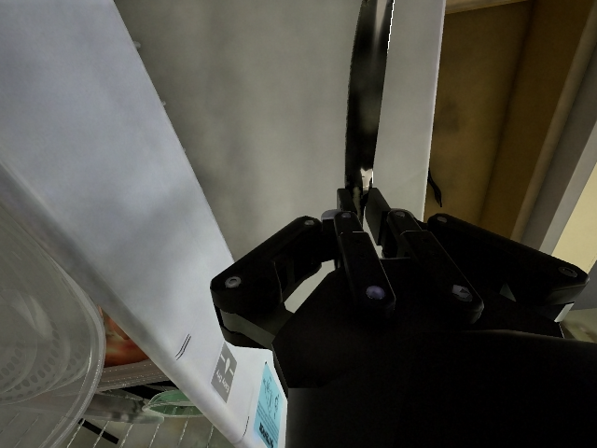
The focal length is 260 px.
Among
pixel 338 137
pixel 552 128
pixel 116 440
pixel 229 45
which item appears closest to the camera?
pixel 229 45

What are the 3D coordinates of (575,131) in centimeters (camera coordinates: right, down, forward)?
(28.0, -9.4, 24.1)

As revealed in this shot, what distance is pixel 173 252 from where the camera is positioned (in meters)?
0.160

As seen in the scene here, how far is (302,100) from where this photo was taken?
0.190 m

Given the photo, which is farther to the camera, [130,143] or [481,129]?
[481,129]

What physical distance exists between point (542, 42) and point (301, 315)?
1.257 ft

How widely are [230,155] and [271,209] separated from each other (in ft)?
0.193

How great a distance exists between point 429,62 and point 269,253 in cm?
17.2

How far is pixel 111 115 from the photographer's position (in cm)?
13.0

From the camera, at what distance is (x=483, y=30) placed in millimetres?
282

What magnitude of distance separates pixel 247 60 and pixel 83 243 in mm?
146

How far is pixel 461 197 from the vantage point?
400 mm

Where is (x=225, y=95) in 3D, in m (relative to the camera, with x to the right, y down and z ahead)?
(-0.052, -0.092, 0.193)

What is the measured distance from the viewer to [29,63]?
99 millimetres

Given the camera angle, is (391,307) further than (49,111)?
No

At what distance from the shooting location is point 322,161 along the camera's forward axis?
0.216 meters

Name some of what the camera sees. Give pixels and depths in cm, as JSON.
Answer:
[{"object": "table knife", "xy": [364, 81], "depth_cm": 13.0}]

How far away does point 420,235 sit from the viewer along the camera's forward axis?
0.328 ft
